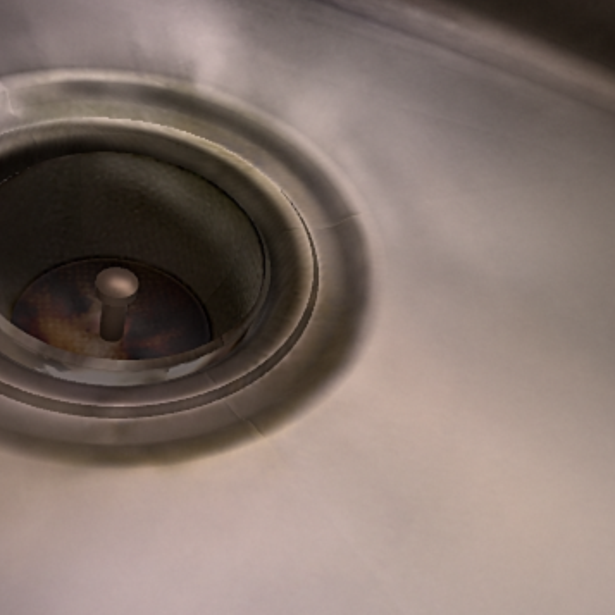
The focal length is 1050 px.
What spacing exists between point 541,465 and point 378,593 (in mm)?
46

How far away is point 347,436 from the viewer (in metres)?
0.205

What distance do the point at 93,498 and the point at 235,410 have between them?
36 millimetres

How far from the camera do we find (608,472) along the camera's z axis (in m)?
0.208

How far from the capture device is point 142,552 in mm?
179

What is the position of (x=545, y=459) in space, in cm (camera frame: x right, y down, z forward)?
(4.7, 3.0, 20.8)

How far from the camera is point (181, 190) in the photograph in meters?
0.263

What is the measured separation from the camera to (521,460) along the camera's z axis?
0.207 m

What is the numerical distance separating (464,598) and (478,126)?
0.448 feet

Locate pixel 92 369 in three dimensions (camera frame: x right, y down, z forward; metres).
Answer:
(-0.044, 0.013, 0.214)

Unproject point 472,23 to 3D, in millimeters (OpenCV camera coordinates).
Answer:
(48, -83, 301)

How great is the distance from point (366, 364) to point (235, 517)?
48 mm

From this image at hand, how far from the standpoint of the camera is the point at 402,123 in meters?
0.274

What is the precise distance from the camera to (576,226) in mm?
258

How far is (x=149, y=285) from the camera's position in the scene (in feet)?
0.883

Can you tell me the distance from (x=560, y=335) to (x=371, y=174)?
63 mm

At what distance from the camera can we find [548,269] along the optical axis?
0.810ft

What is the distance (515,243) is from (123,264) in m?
0.100
